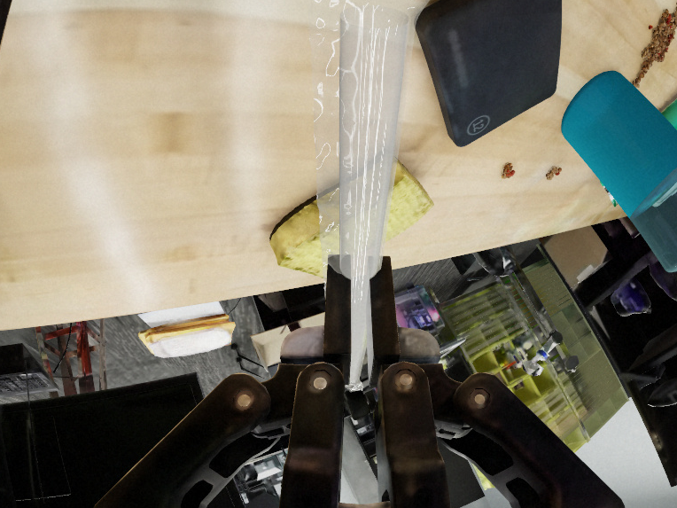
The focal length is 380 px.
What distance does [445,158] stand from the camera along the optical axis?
0.951 ft

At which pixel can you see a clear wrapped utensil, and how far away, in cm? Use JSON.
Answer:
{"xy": [362, 14], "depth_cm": 5.1}

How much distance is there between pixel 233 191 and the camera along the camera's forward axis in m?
0.228

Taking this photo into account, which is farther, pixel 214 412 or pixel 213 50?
pixel 213 50

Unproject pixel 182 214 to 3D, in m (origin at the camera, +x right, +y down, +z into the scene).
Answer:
(-0.097, -0.024, 0.226)

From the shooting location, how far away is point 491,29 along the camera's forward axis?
0.550 feet

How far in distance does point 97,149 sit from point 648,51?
46.3cm

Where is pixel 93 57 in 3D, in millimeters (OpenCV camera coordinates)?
(-101, -79, 120)

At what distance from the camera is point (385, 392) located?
0.288 ft

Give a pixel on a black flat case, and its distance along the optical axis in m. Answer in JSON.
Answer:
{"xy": [478, 78], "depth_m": 0.199}

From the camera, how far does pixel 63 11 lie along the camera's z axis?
98 mm

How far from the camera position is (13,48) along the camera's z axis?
0.317 ft

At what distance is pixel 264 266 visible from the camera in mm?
321

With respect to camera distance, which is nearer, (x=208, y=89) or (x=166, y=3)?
(x=166, y=3)

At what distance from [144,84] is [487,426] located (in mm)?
179

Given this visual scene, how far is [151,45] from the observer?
5.08 inches

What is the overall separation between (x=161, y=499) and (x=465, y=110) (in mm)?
244

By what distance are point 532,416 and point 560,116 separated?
12.71 inches
